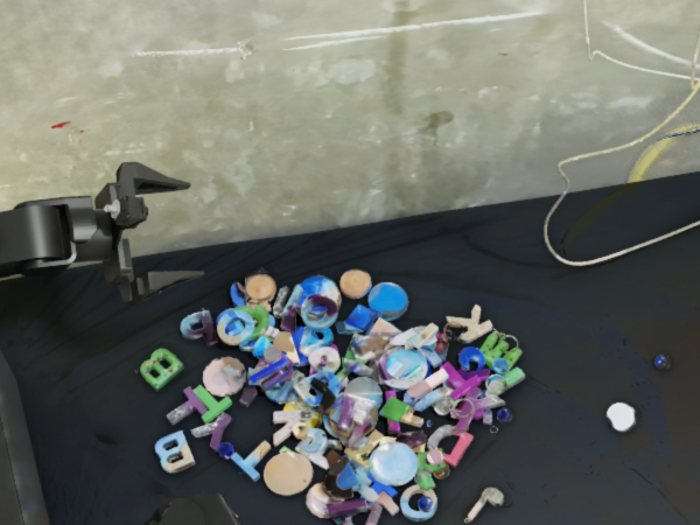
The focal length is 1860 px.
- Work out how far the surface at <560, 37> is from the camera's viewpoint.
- 211 cm
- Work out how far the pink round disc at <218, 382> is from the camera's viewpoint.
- 229 cm
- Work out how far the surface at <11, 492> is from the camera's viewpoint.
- 198 cm
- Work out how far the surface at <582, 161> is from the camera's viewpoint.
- 234 cm
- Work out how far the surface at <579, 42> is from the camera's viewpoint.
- 212 cm
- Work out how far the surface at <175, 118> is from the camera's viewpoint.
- 214 cm
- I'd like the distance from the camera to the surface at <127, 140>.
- 217 cm
